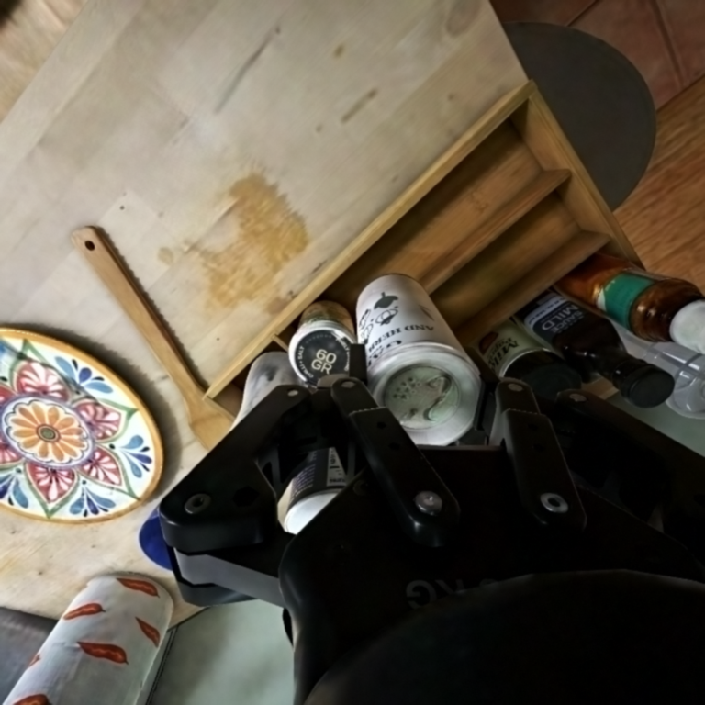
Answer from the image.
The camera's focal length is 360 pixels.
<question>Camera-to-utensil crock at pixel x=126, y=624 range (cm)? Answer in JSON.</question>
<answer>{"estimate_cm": 46.3}</answer>
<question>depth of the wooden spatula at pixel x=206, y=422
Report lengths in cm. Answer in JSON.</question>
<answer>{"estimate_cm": 40.2}</answer>
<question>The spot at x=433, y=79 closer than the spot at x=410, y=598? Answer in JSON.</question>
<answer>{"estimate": false}</answer>
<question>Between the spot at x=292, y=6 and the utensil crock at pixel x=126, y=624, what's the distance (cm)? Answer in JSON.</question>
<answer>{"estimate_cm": 68.5}</answer>
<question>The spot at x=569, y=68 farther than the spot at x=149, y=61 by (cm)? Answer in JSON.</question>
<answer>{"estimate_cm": 24.2}</answer>
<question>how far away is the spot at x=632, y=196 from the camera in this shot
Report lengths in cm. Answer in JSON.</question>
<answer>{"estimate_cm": 116.5}</answer>
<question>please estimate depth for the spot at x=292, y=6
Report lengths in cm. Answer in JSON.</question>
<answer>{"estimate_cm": 26.0}</answer>
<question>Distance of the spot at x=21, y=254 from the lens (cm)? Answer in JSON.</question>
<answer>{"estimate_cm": 33.1}</answer>
